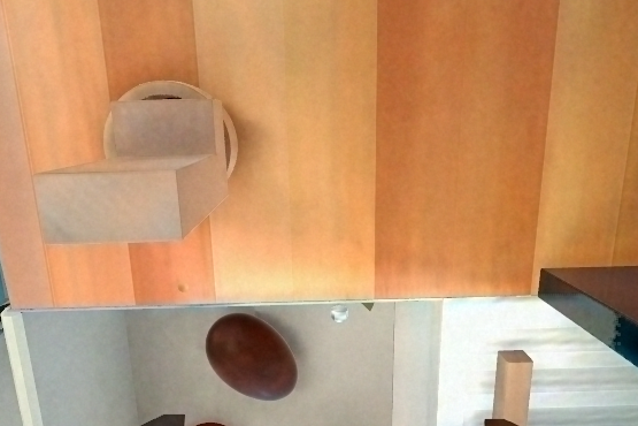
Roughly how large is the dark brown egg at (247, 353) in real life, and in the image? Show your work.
Actual span ≈ 5.8 cm
Endpoints: (215, 321), (288, 394)
Apparent span = √((288 - 215)² + (394 - 321)²) = 103 px
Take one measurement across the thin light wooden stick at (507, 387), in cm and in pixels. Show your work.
Actual span ≈ 1.3 cm
Endpoints: (494, 386), (529, 389)
Apparent span = √((529 - 494)² + (389 - 386)²) = 35 px
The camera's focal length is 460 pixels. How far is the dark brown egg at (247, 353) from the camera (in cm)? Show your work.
Depth = focal length × actual span / apparent span = 460 × 5.8 / 103 = 25.9 cm
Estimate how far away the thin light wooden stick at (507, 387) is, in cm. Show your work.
Depth = focal length × actual span / apparent span = 460 × 1.3 / 35 = 17.1 cm
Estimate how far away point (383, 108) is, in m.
0.157
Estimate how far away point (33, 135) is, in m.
0.157
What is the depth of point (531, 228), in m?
0.169
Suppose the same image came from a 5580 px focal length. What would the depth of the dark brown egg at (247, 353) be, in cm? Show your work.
Depth = focal length × actual span / apparent span = 5580 × 5.8 / 103 = 314.2 cm
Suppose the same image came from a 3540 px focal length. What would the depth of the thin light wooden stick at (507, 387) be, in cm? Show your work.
Depth = focal length × actual span / apparent span = 3540 × 1.3 / 35 = 131.5 cm
